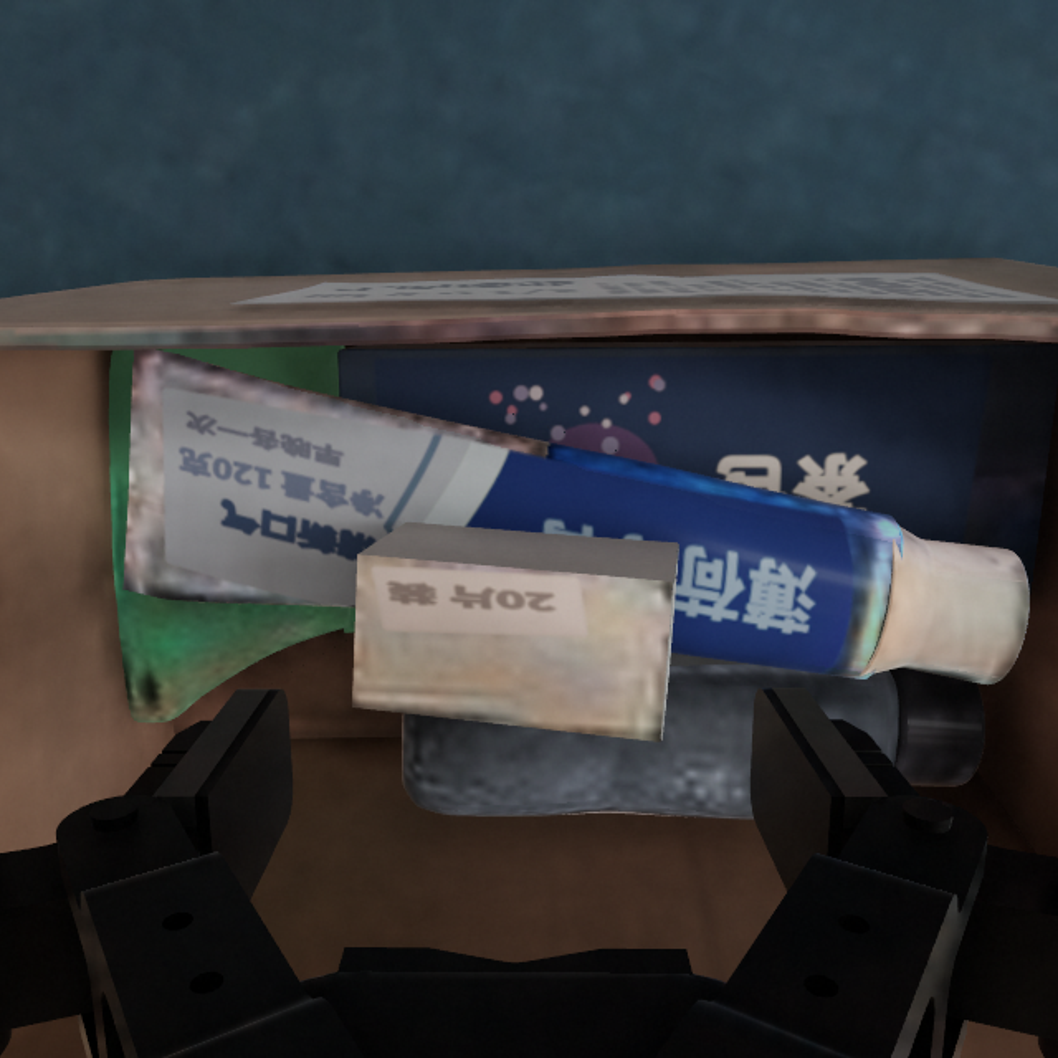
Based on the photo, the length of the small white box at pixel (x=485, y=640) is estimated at 6.1 centimetres.
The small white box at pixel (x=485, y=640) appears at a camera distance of 18.5 centimetres.
